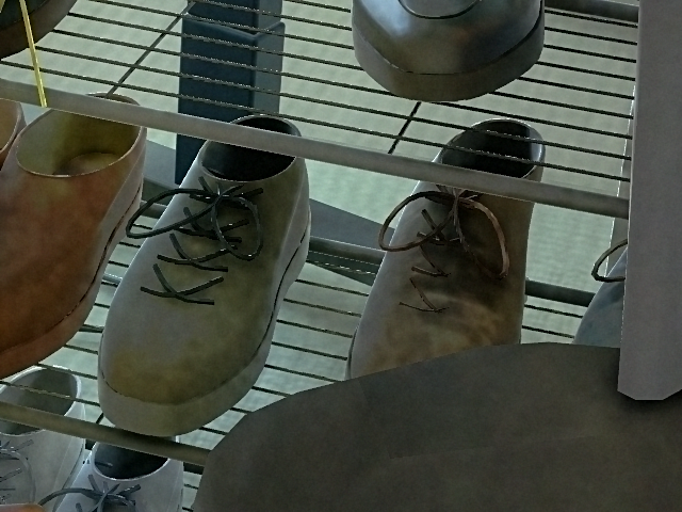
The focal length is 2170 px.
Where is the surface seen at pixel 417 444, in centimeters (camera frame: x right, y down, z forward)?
(3.5, 8.7, 100.0)

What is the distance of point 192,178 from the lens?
1.366 metres

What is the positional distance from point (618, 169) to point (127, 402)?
3.876ft

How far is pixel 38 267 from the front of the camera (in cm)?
132.0

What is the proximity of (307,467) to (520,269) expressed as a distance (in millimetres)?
346

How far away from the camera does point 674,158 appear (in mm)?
912

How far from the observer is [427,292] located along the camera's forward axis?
51.30 inches

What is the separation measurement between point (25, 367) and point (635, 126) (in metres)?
0.521

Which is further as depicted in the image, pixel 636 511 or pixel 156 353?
pixel 156 353

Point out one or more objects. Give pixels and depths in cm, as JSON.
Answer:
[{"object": "shoe rack", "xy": [291, 144], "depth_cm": 113.8}, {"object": "grey lace-up shoe", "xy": [200, 355], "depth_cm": 125.2}]

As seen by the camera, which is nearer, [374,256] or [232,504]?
[232,504]

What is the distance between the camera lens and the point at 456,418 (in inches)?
39.30

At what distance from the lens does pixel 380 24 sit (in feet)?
3.723

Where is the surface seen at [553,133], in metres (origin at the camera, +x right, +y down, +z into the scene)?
(0.234, -0.134, 2.393)

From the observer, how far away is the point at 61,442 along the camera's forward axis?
4.974 ft

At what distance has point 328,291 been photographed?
207.8cm

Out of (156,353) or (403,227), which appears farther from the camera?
(403,227)

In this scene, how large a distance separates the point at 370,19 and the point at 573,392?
0.262 metres
